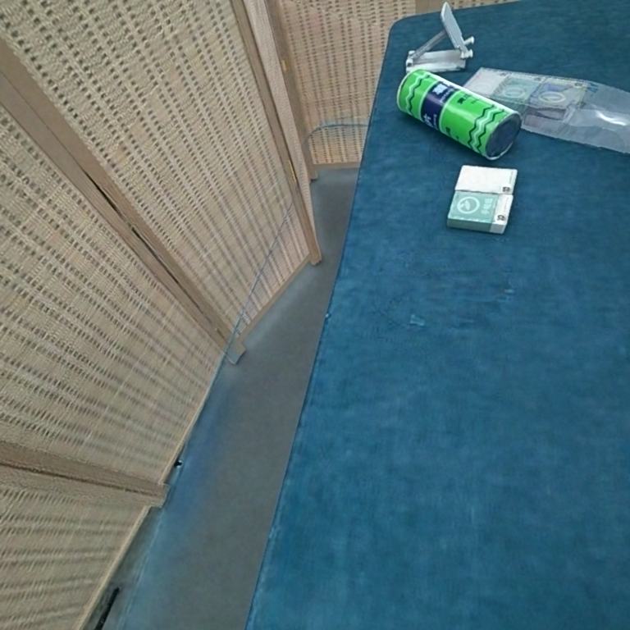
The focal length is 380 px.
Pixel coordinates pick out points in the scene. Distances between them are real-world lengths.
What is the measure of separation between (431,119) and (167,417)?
38.66 inches

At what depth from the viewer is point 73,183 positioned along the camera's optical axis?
68.7cm

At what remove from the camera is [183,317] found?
1048mm

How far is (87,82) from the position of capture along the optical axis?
2.128 feet

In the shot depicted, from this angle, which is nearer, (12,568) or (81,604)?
(12,568)

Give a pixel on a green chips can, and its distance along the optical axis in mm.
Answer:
[463,116], 557 mm

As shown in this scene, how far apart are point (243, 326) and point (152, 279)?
437mm

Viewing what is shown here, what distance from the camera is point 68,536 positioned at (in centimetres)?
86.5

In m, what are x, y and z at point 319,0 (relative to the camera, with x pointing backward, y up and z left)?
(-1.201, 0.997, -0.014)

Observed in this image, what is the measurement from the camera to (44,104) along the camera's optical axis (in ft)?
2.005

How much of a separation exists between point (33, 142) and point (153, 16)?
12.49 inches

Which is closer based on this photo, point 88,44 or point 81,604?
point 88,44

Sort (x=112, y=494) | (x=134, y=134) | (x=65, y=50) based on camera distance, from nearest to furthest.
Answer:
(x=65, y=50) < (x=134, y=134) < (x=112, y=494)

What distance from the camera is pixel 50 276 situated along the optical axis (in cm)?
69.0

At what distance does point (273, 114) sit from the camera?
3.321 ft

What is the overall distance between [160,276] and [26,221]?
320mm

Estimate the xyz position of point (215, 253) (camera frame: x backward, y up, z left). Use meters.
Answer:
(-1.060, 0.173, 0.279)

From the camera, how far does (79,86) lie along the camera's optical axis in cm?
64.2
